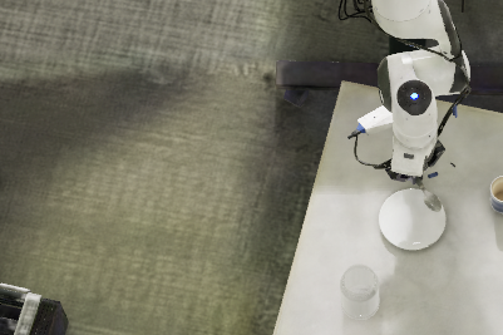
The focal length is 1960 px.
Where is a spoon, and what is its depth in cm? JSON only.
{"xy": [435, 206], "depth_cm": 406.9}
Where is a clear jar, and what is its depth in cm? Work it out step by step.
Pixel: (353, 285)
Opposite edges: (341, 292), (378, 290)
Size in pixels = √((378 − 341)² + (292 − 290)²) = 37 px
True size ≈ 7.5 cm
Depth = focal length × true size / size in pixels = 1960 × 7.5 / 37 = 397.3 cm
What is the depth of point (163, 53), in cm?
479.8
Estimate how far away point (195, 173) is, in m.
4.669
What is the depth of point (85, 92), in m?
4.764
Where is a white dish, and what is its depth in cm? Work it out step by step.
Pixel: (399, 222)
Opposite edges: (385, 200), (436, 239)
Size in pixels = √((436 − 385)² + (239 − 200)²) = 64 px
True size ≈ 13.7 cm
Depth = focal length × true size / size in pixels = 1960 × 13.7 / 64 = 419.6 cm
